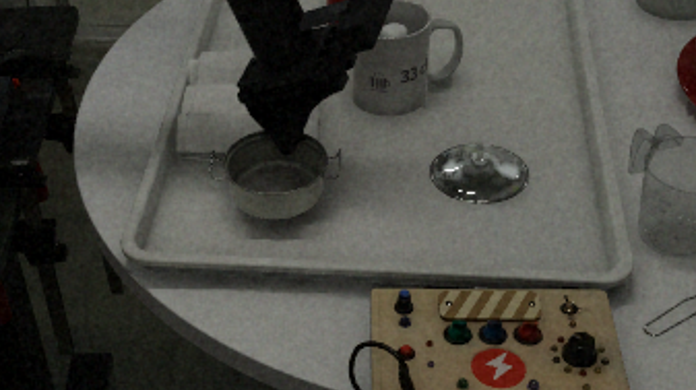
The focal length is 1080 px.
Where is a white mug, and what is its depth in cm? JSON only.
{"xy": [391, 75], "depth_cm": 111.0}
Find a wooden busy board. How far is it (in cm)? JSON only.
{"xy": [507, 388], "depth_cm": 82.7}
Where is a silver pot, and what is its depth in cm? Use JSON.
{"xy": [263, 176], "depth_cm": 105.5}
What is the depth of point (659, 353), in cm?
87.7
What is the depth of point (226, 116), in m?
1.12
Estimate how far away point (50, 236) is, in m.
1.11
